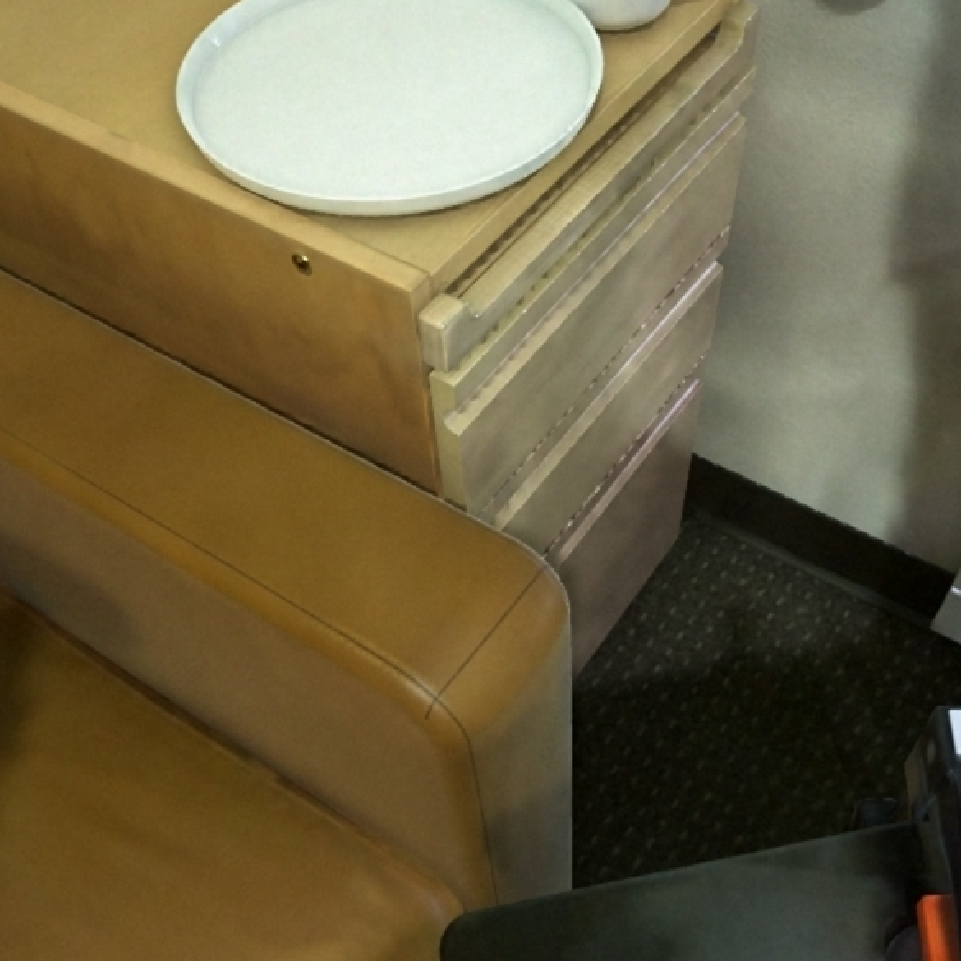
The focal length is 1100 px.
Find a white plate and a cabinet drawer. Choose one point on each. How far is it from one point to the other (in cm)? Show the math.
White plate: at (377, 140), depth ≈ 66.5 cm
Cabinet drawer: at (651, 363), depth ≈ 92.4 cm
Offset across the image ≈ 21.6 cm
Depth offset = 92.4 - 66.5 = 25.9 cm
Distance = √(offset across the image² + depth offset²) = √(21.6² + 25.9²) = 33.7 cm
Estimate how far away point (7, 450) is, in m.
0.605
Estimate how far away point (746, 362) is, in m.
1.172
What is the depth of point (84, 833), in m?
0.718
